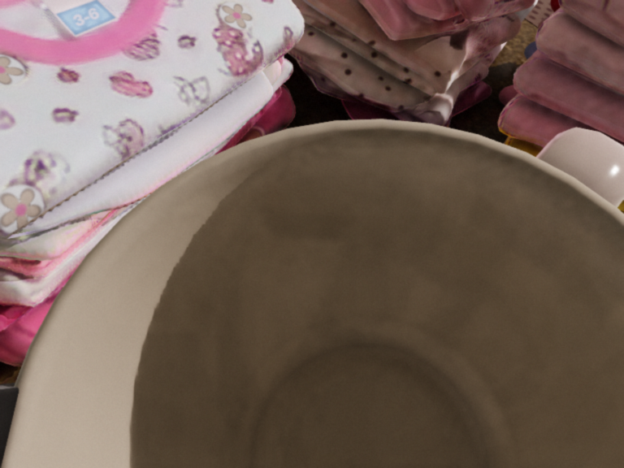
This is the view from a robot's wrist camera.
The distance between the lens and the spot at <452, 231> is 9.0 cm.
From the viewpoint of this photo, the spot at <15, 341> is 23.3 cm away.
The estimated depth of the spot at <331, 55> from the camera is 38.0 cm.
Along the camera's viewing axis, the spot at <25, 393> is 6.5 cm out.
